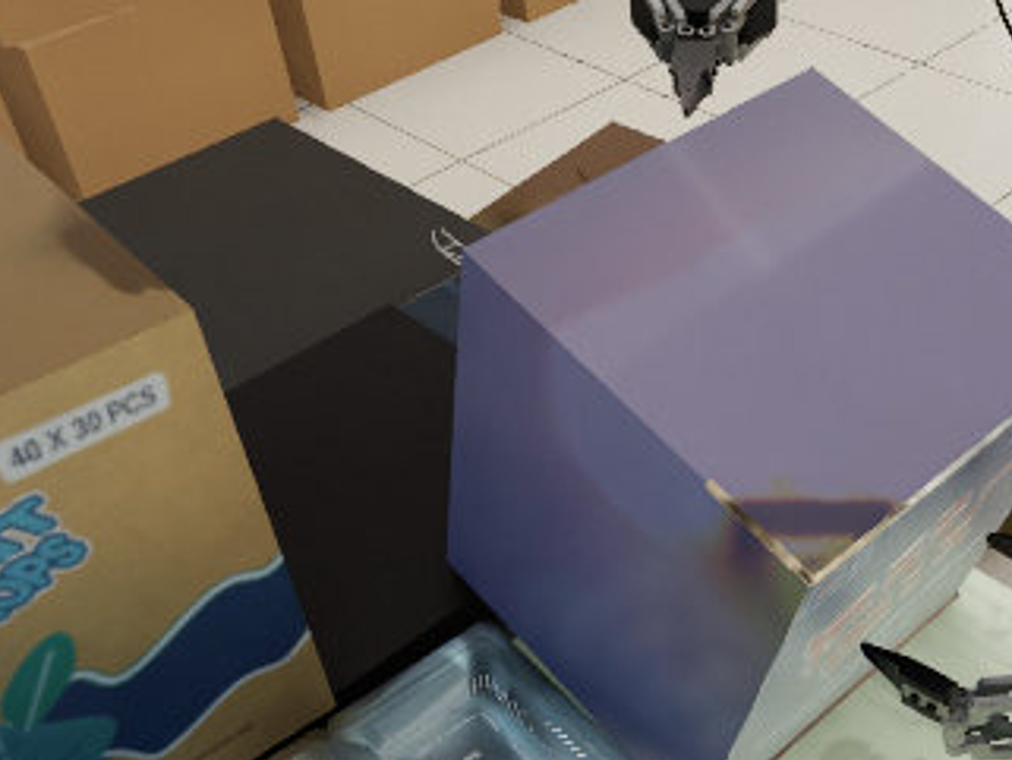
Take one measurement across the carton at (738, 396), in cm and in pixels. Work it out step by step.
Physical span ≈ 35.1 cm
Opposite edges: (501, 617), (965, 186)
Span in the image = √((965 − 501)² + (617 − 186)²) = 633 px
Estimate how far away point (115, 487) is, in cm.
59.2
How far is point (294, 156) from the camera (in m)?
1.323
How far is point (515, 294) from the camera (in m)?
0.599
